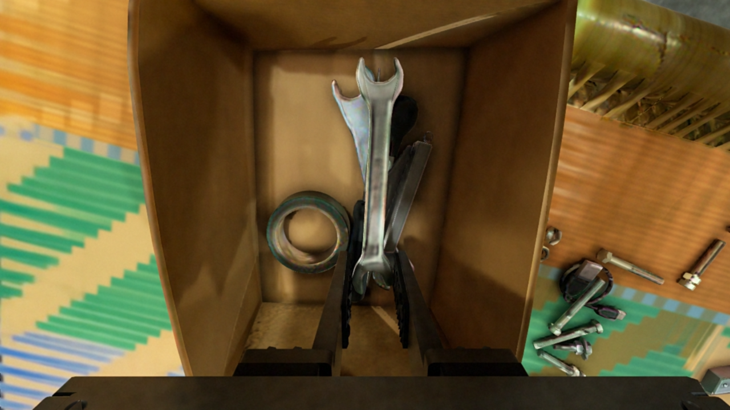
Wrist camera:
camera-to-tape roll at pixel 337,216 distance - 0.22 metres
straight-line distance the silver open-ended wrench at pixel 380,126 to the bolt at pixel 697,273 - 0.27 metres
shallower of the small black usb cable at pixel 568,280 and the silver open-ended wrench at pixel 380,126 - The silver open-ended wrench
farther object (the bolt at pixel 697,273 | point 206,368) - The bolt at pixel 697,273
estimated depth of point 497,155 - 0.17 metres
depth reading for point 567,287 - 0.26 metres
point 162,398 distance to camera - 0.09 metres
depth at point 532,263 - 0.14 metres
